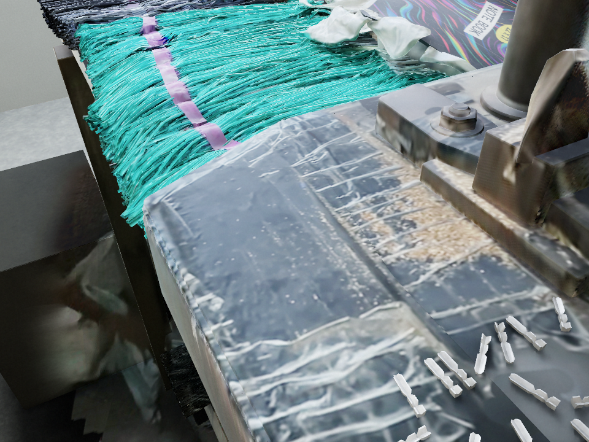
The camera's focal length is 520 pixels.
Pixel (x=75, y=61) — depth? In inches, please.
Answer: 28.5 inches
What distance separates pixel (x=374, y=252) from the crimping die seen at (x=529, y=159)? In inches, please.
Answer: 2.9 inches
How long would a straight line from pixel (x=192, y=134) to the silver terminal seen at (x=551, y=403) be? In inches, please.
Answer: 10.8 inches
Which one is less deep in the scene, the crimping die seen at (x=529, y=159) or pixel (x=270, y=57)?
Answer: the crimping die seen at (x=529, y=159)
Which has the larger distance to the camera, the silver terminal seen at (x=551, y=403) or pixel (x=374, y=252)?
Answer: pixel (x=374, y=252)
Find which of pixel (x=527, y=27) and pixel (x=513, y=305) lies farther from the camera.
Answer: pixel (x=527, y=27)
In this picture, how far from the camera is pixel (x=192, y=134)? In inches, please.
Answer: 14.2 inches
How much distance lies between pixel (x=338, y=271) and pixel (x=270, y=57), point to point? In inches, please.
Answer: 12.0 inches
